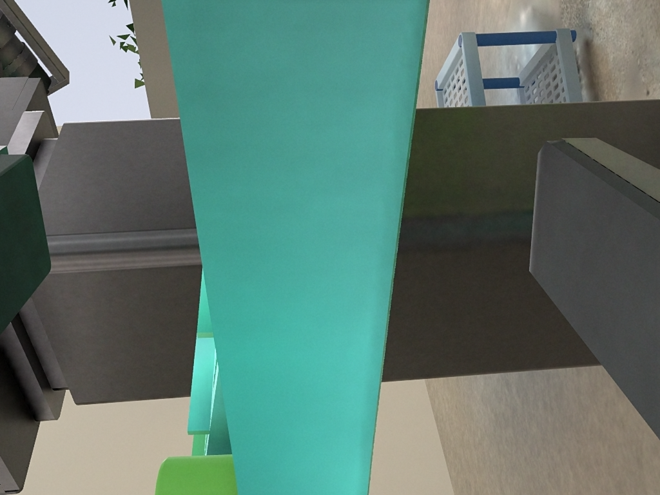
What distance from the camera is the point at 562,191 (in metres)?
0.069

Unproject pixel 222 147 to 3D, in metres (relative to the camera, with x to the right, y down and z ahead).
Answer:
(-0.011, -0.010, 0.066)

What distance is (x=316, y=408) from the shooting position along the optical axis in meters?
0.099

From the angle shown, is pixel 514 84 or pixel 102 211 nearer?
pixel 102 211

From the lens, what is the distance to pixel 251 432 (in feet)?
0.336

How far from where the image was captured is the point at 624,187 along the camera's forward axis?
0.192 feet

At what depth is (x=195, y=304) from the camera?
423 millimetres

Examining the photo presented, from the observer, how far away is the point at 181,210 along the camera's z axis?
414 millimetres

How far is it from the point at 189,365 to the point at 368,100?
16.64 inches

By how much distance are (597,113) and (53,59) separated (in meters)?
0.622

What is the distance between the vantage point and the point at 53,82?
0.813 metres

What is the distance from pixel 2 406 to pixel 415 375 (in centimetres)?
28.4

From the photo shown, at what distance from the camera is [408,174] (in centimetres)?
44.7

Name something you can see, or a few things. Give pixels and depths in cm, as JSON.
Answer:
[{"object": "grey blue shelf rack", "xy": [552, 46], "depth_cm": 120.1}]

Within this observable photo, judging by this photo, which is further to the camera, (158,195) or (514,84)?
(514,84)

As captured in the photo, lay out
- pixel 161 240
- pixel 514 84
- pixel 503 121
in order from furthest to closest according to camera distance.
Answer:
pixel 514 84, pixel 503 121, pixel 161 240

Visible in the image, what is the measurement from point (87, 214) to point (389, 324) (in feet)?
0.688

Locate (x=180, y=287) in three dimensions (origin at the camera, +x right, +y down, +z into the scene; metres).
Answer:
(-0.093, 0.025, 0.412)
